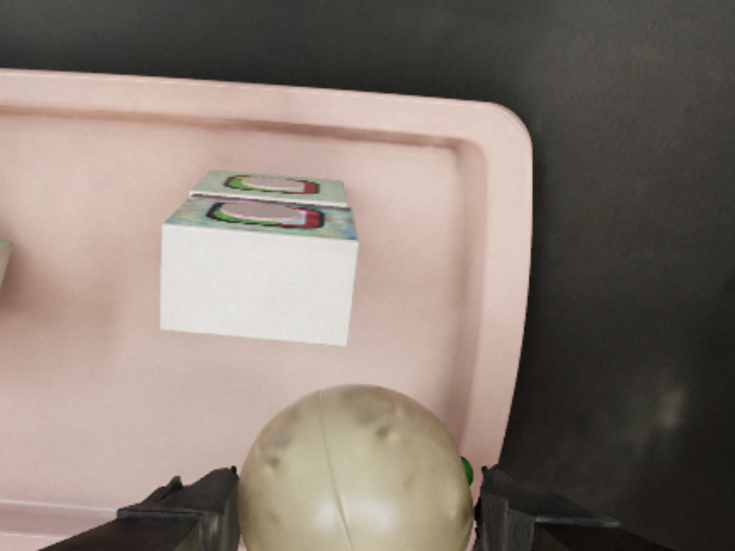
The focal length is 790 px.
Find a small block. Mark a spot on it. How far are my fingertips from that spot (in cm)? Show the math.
Where the fingertips would meet: pixel (353, 485), depth ≈ 14.7 cm
Small block: pixel (249, 249), depth ≈ 14.7 cm
Ahead = object depth - fingertip depth = 14.7 - 14.7 = 0.0 cm
Right of the fingertips ≈ -1.9 cm
Down from the fingertips ≈ -4.4 cm
Straight-line distance = √(ahead² + right² + down²) = √(0.0² + (-1.9)² + (-4.4)²) = 4.8 cm
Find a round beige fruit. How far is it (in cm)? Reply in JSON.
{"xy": [330, 463], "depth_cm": 12.4}
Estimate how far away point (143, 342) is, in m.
0.234
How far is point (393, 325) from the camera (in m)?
0.229
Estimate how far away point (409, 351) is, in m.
0.232
